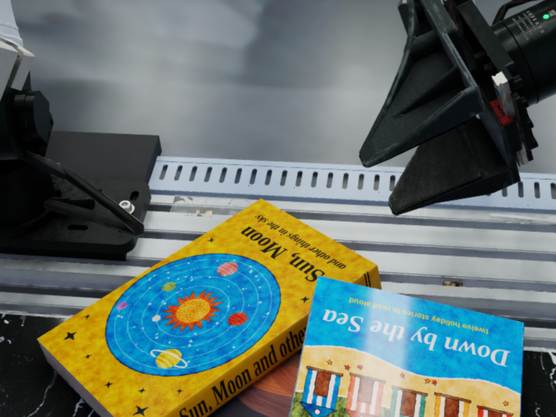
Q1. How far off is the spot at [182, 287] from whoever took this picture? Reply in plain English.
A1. Seen from the camera, the spot at [182, 287] lies at a depth of 69.0 centimetres.

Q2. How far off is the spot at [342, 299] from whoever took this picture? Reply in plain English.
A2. Seen from the camera, the spot at [342, 299] lies at a depth of 60.2 centimetres.

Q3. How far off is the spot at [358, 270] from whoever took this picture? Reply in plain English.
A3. Seen from the camera, the spot at [358, 270] lies at a depth of 66.7 centimetres.

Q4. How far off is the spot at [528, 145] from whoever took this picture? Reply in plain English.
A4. Seen from the camera, the spot at [528, 145] lies at a depth of 61.6 centimetres.

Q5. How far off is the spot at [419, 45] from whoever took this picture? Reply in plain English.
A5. Seen from the camera, the spot at [419, 45] lies at a depth of 60.6 centimetres.

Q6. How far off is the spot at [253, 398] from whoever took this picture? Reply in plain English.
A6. Seen from the camera, the spot at [253, 398] lies at a depth of 62.7 centimetres.

